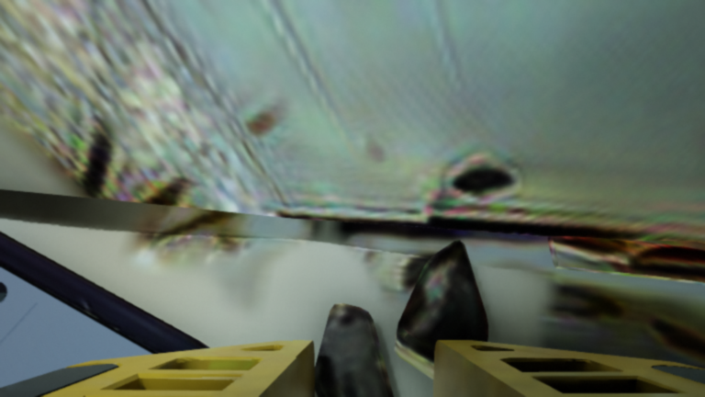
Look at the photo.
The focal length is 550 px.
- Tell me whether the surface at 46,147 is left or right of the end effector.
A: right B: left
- B
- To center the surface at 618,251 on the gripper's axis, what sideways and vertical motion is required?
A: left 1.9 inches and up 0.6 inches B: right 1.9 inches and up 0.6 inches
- B
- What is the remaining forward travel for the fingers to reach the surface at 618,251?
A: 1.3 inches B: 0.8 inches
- B
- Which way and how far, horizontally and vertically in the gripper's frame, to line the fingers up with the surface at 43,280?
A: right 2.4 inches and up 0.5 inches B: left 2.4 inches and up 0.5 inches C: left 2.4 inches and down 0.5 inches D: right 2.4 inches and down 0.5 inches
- B
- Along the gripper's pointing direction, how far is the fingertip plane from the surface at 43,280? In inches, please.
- 0.4 inches
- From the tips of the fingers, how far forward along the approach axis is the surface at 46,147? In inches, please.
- 0.4 inches
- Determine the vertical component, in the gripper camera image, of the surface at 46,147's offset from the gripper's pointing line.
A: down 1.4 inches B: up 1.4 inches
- B
